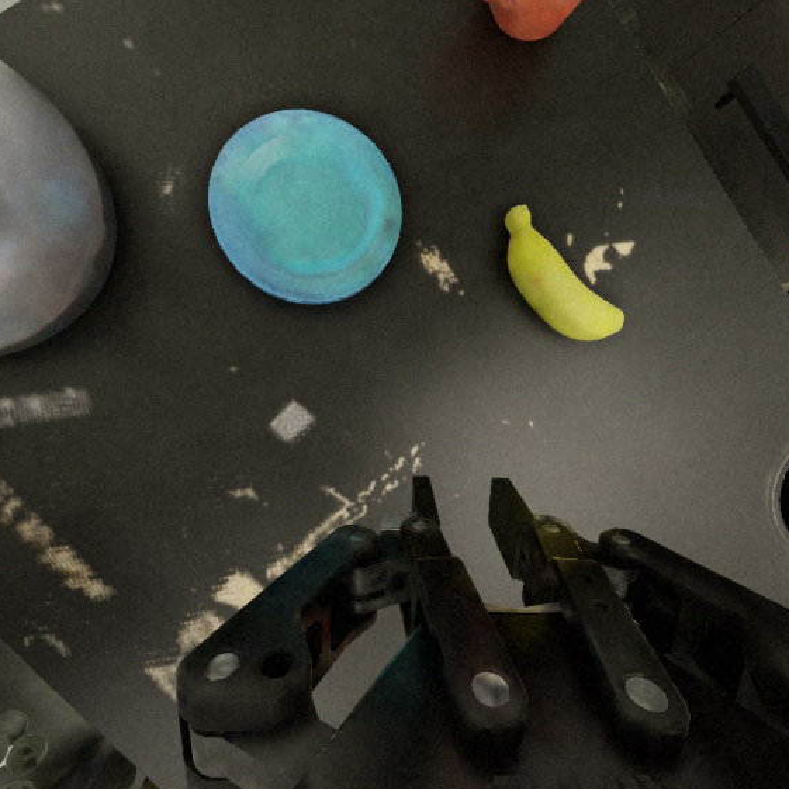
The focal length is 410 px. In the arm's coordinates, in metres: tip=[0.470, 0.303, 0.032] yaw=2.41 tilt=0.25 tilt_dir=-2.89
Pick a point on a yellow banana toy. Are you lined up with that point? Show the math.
Yellow banana toy: at (532, 262)
Going straight down, the gripper lands at: (419, 466)
Error right in the picture: about 0.056 m
Error up in the picture: about 0.116 m
Picture right, in the arm's axes = (cos(yaw), sin(yaw)) = (cos(2.41), sin(2.41)) = (-0.744, 0.668)
Picture up, in the arm's axes = (-sin(yaw), cos(yaw)) = (-0.668, -0.744)
Move = error right * picture right + error up * picture up = 0.056 * (-0.744, 0.668) + 0.116 * (-0.668, -0.744) = (-0.119, -0.049) m
Goal = tip + move = (0.470, 0.303) + (-0.119, -0.049) = (0.351, 0.254) m
Length of the move = sqrt((-0.119)^2 + (-0.049)^2) = 0.129 m
Lined up (within 0.02 m)? 0.129 >= 0.02, so no
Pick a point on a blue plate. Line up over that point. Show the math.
Blue plate: at (332, 190)
Going straight down, the gripper lands at: (419, 466)
Error right in the picture: about -0.053 m
Error up in the picture: about 0.152 m
Picture right, in the arm's axes = (cos(yaw), sin(yaw)) = (cos(2.41), sin(2.41)) = (-0.744, 0.668)
Picture up, in the arm's axes = (-sin(yaw), cos(yaw)) = (-0.668, -0.744)
Move = error right * picture right + error up * picture up = -0.053 * (-0.744, 0.668) + 0.152 * (-0.668, -0.744) = (-0.062, -0.148) m
Goal = tip + move = (0.470, 0.303) + (-0.062, -0.148) = (0.408, 0.155) m
Length of the move = sqrt((-0.062)^2 + (-0.148)^2) = 0.160 m
Already lined up (within 0.02 m)? 0.160 >= 0.02, so no
